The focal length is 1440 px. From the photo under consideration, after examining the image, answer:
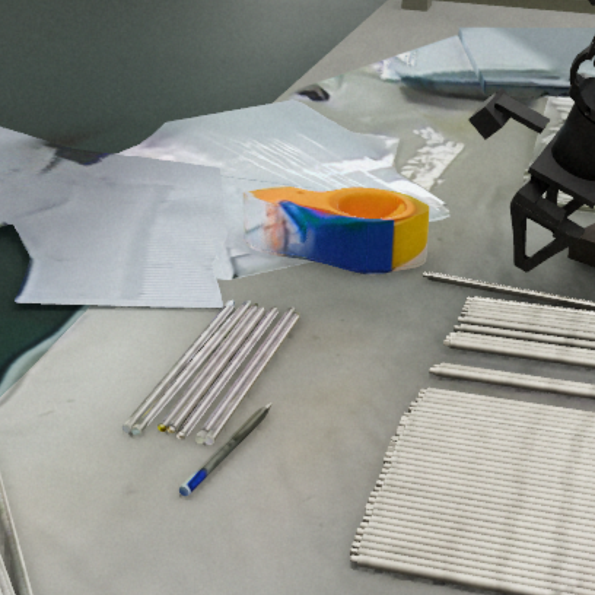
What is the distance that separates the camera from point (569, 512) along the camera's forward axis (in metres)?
1.000

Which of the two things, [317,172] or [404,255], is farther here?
[317,172]

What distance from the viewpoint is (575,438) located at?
109.1cm

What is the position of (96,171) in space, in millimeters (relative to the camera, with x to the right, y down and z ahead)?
(-215, -135, 1563)

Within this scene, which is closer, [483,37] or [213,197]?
[213,197]

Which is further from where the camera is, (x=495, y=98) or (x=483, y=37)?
(x=483, y=37)

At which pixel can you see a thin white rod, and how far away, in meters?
(457, 562), 0.946 meters

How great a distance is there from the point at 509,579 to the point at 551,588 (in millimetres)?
28

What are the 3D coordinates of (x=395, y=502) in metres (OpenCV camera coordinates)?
(0.069, 0.144, 1.008)

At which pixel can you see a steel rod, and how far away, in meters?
(503, 289), 1.332 meters

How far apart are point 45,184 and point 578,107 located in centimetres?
57.4

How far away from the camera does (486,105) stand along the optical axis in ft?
4.230

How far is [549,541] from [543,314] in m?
0.352

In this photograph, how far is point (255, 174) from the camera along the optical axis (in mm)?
1599

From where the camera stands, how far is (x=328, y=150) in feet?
5.478

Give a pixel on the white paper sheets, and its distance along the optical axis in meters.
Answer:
[92, 250], 1.396 meters

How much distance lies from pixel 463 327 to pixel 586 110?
0.695ft

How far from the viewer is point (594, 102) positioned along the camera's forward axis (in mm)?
1240

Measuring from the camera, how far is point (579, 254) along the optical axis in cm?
140.2

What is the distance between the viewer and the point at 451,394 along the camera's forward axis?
3.775ft
